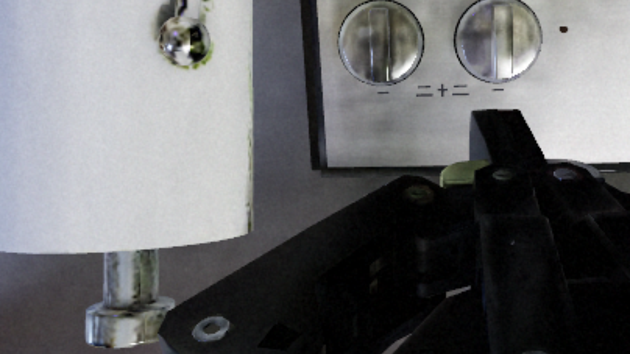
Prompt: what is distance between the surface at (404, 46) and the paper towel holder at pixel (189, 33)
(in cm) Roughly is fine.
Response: 16

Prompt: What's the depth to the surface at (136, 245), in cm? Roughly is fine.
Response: 24

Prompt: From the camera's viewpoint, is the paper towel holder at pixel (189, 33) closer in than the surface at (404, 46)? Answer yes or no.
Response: Yes

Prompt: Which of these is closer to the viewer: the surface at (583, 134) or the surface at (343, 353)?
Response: surface at (343, 353)

